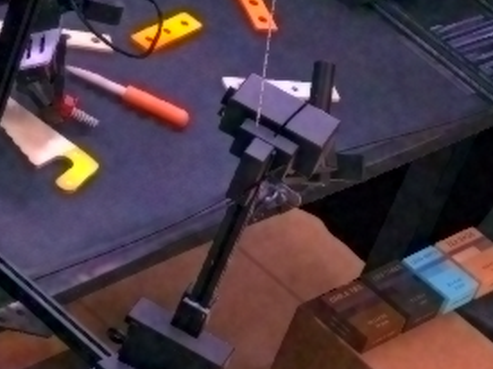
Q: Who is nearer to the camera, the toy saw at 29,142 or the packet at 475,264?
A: the toy saw
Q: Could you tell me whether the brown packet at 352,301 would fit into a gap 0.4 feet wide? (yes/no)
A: yes
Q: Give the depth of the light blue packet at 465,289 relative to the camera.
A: 11.5 feet
